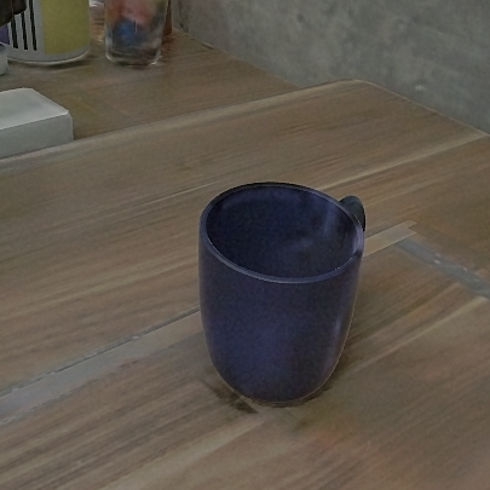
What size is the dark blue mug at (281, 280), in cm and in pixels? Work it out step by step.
Physical size ≈ 12.4 cm
Edges: (281, 182), (281, 402)
Size in pixels = 402 - 182 = 220 px
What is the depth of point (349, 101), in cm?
78.6
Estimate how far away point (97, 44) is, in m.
0.958
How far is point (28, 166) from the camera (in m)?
0.603
